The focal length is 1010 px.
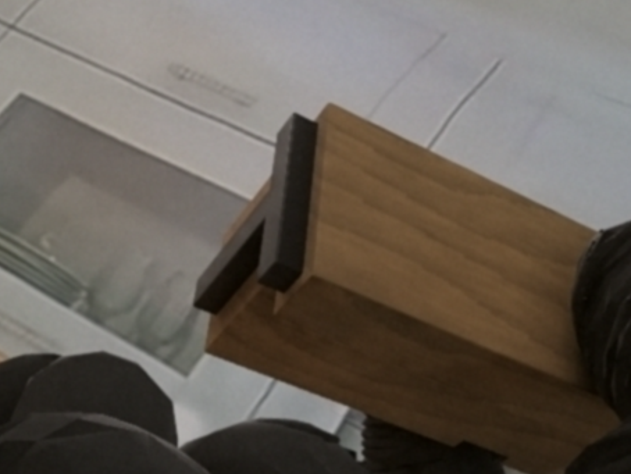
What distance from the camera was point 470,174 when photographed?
114mm

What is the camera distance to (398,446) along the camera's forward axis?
13.0 cm

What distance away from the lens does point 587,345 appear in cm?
9.6

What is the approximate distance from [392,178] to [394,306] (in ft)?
0.054

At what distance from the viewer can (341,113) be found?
0.355ft

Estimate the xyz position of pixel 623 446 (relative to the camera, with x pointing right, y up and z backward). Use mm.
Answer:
(20, -14, -66)

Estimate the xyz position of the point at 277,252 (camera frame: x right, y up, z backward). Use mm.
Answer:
(-4, -1, -95)

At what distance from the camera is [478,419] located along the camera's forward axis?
0.120 meters

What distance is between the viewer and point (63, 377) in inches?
2.68

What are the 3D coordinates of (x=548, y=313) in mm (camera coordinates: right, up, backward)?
(24, -8, -107)

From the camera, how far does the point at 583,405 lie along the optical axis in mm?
105

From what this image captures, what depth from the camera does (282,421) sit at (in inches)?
3.65

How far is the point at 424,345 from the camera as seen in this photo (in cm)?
10.0
